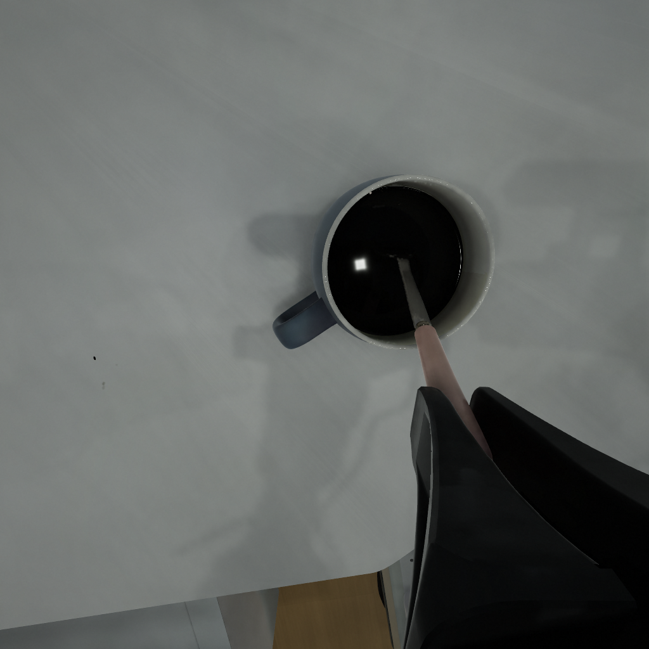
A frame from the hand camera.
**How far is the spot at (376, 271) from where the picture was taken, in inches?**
Its depth is about 7.7 inches.

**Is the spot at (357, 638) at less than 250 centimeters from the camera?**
yes

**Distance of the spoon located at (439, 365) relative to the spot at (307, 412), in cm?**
It comes to 16.2 centimeters.

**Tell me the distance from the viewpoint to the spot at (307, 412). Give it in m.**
Somewhere near 0.262 meters.

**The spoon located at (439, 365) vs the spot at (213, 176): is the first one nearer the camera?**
yes

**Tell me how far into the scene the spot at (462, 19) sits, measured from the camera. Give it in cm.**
I'd estimate 21.0 centimeters.

